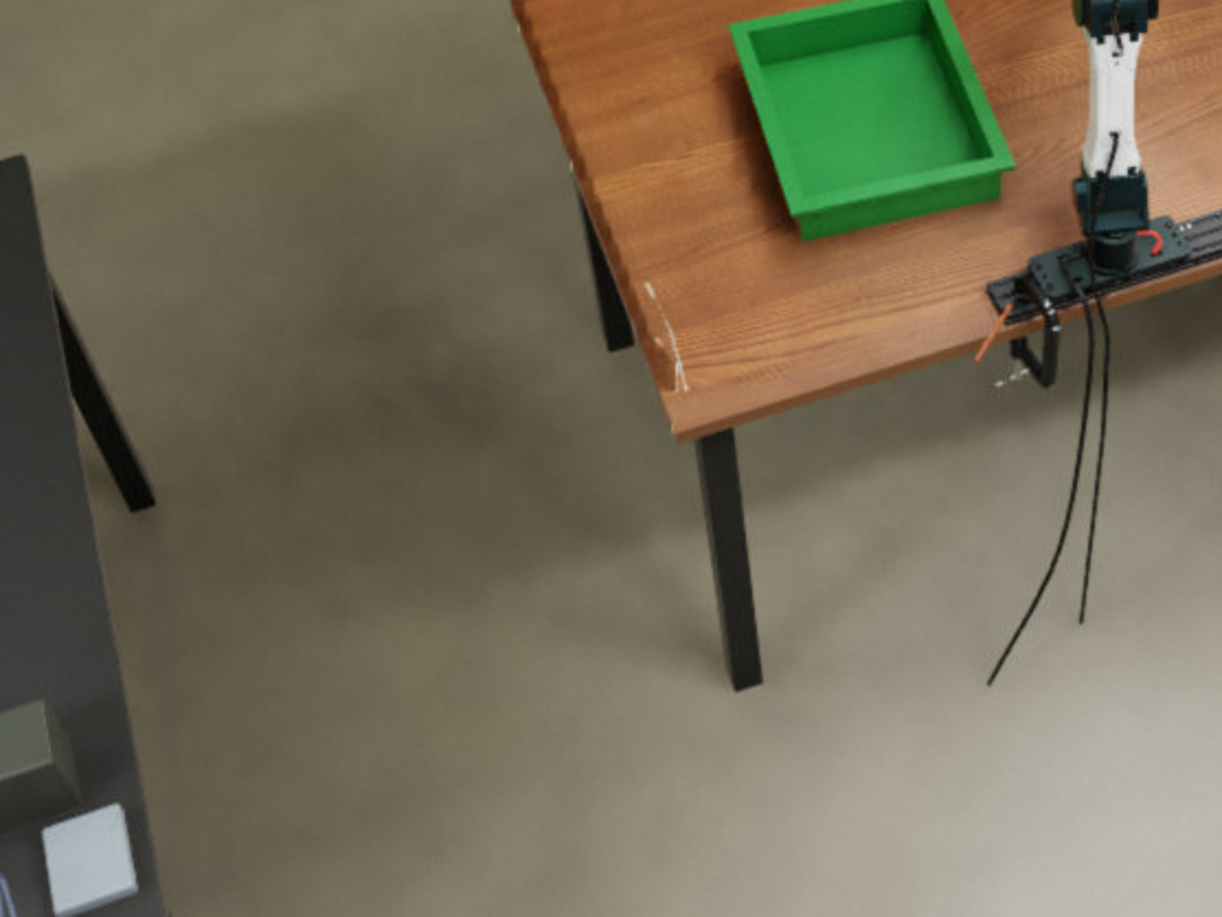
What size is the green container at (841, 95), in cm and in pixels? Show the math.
Physical size ≈ 29.5 cm
Edges: (763, 133), (980, 86)
Size in the image = √((980 − 763)² + (133 − 86)²) = 222 px
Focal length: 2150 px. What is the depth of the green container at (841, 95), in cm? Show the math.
Distance = focal length × physical size ÷ size in the image = 2150 × 29.5 ÷ 222 = 285.7 cm
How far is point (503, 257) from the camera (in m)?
3.715
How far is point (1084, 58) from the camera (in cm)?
297.3
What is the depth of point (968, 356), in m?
3.562
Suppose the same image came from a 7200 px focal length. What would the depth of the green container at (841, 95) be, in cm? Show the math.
Distance = focal length × physical size ÷ size in the image = 7200 × 29.5 ÷ 222 = 956.8 cm
